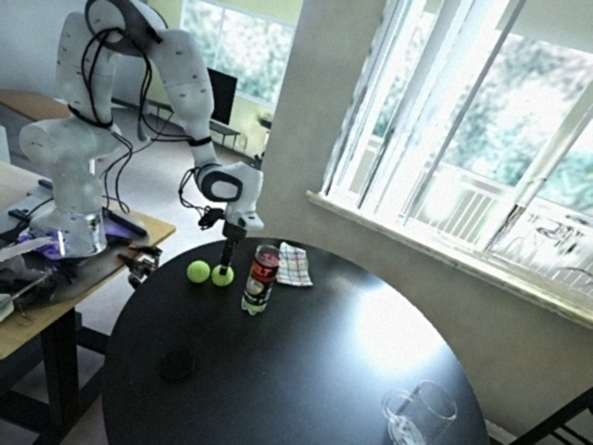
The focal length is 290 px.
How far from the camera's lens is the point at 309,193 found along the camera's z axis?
1578 millimetres

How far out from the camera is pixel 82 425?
1.127 m

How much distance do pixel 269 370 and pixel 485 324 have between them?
4.183 feet

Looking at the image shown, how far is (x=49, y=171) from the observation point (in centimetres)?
70.9

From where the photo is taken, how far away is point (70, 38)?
23.89 inches

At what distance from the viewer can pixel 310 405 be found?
68.1 cm

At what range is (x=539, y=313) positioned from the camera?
1346 millimetres

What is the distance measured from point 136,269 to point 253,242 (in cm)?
46.1

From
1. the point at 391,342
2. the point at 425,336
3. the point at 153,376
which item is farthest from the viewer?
the point at 425,336

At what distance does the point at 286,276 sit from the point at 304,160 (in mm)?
739

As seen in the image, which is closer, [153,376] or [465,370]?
[153,376]

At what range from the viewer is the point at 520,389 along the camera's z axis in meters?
1.491

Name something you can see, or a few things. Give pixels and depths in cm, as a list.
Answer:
- black lid (168, 367): 64.9 cm
- clear tube (263, 277): 79.9 cm
- clear glass container (407, 424): 63.8 cm

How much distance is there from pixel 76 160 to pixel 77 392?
851mm

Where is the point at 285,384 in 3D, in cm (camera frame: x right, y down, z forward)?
(-2.6, 40.0, 70.9)

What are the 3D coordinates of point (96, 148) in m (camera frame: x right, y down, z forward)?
(-0.528, -0.195, 0.756)

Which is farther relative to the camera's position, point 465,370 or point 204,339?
point 465,370

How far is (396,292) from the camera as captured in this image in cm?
122.1
